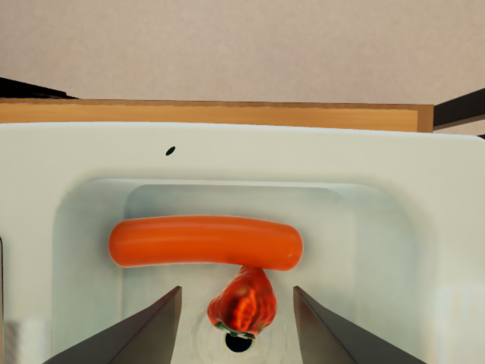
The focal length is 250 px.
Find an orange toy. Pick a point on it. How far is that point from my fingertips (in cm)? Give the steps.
Where the fingertips would meet: pixel (237, 297), depth ~ 13.4 cm
Orange toy: pixel (183, 240), depth ~ 13.6 cm
Ahead = object depth - fingertip depth = 13.6 - 13.4 = 0.2 cm
Right of the fingertips ~ -2.9 cm
Down from the fingertips ~ -3.0 cm
Straight-line distance = sqrt(ahead**2 + right**2 + down**2) = sqrt(0.2**2 + (-2.9)**2 + (-3.0)**2) = 4.2 cm
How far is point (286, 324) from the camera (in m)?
0.166
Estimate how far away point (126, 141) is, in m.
0.104
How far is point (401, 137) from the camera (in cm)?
10.4
